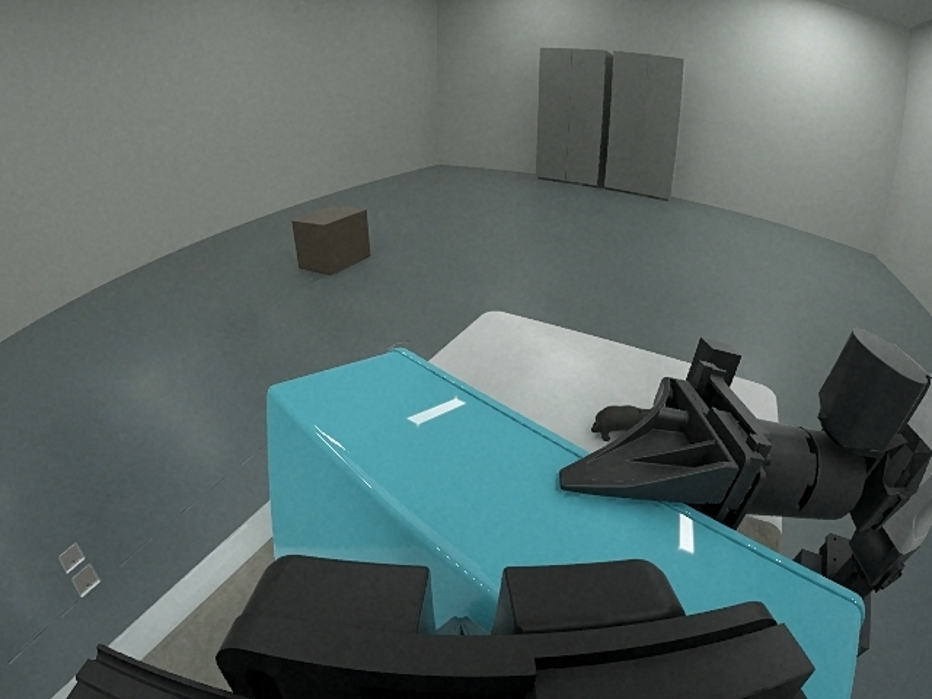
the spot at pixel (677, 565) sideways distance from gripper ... Right 0.084m
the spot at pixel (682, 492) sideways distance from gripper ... Right 0.097m
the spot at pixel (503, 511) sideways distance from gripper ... Right 0.017m
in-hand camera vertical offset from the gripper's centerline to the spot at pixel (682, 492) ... Up 0.026m
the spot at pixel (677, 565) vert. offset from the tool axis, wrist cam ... Up 0.013m
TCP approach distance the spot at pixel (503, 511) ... 0.035m
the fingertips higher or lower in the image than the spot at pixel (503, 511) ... Lower
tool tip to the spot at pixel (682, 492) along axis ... 0.042m
